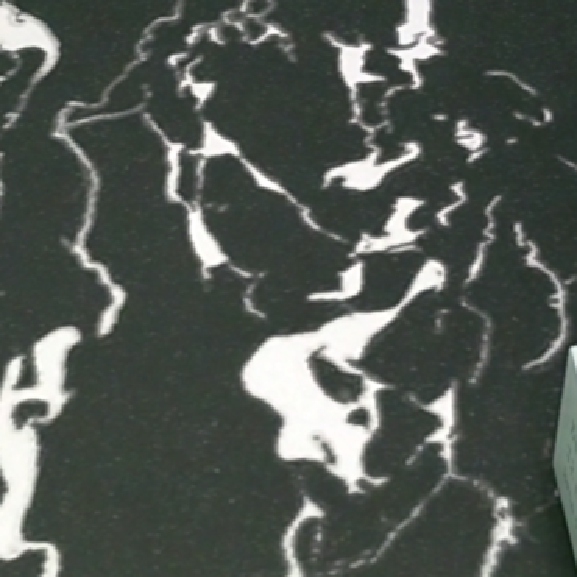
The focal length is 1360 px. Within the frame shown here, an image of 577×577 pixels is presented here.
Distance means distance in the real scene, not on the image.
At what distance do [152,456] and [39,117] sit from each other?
103 millimetres

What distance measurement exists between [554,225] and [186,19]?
112 millimetres

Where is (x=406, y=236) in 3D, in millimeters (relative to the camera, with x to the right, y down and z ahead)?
(24, -11, 280)

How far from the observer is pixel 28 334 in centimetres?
26.7

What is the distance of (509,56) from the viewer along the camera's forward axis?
1.055 ft

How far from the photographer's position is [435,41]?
0.33 m

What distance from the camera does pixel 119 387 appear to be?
25.6cm

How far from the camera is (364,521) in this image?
23.1cm

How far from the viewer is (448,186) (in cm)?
29.0

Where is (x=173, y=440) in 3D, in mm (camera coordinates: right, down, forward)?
(-21, 28, 246)

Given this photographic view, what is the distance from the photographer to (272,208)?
11.36 inches

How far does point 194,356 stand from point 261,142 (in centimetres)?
6.4

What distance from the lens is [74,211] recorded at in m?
0.29

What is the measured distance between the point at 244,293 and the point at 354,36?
89 mm

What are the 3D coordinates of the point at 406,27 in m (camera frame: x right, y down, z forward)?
(0.029, -0.063, 0.332)

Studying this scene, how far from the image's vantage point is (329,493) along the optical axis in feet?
0.77
